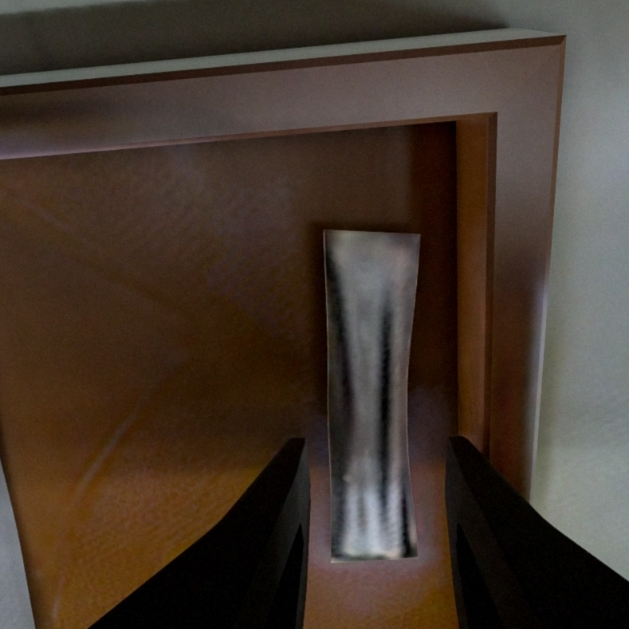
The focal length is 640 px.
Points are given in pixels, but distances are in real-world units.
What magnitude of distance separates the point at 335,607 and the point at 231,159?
0.372ft

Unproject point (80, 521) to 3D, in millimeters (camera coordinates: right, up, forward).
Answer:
(-53, -47, 149)

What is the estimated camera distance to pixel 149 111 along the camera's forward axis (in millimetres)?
81

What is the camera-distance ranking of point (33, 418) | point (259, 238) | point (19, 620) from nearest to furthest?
point (259, 238) → point (33, 418) → point (19, 620)

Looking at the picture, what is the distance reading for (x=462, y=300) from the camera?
0.11 metres

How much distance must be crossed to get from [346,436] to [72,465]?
0.198 ft

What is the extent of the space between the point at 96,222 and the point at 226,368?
0.117ft

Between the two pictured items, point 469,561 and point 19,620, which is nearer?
point 469,561

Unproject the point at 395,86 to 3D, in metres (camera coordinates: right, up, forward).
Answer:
(0.010, 0.028, 0.077)

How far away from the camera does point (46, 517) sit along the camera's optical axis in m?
0.15

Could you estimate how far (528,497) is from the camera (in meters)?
0.11

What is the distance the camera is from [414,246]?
0.11 metres

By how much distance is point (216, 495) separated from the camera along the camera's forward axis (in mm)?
142

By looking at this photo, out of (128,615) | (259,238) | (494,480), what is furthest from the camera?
(259,238)

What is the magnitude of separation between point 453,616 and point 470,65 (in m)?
0.14

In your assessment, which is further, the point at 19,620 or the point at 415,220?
the point at 19,620

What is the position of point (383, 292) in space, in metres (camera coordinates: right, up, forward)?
(0.012, 0.004, 0.109)

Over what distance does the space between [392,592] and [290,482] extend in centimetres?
7.9

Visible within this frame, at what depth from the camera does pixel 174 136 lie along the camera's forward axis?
0.08 metres

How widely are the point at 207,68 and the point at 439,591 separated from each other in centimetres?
13.0

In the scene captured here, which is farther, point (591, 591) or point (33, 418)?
point (33, 418)

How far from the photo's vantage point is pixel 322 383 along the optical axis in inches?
4.94

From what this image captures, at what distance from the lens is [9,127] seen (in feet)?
0.27
